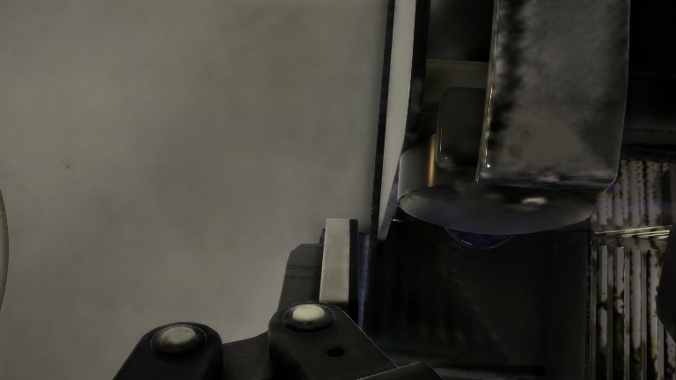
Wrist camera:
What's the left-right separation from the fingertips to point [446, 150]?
0.3 cm to the left
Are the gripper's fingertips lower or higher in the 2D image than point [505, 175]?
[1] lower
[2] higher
[1]
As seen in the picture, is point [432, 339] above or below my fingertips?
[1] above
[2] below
[2]
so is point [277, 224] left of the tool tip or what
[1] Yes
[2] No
[1]
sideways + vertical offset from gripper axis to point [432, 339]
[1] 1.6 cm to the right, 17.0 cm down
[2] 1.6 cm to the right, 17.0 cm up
[1]
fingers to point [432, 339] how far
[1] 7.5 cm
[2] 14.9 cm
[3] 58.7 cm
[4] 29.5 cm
[4]
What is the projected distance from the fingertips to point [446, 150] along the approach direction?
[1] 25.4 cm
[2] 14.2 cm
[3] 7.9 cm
[3]
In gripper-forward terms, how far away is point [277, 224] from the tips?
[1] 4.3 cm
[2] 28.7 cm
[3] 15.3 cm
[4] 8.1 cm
[2]
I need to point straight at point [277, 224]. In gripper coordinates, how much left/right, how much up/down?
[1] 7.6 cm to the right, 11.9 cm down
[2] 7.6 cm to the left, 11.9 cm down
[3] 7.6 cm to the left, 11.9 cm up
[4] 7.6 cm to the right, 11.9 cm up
[2]
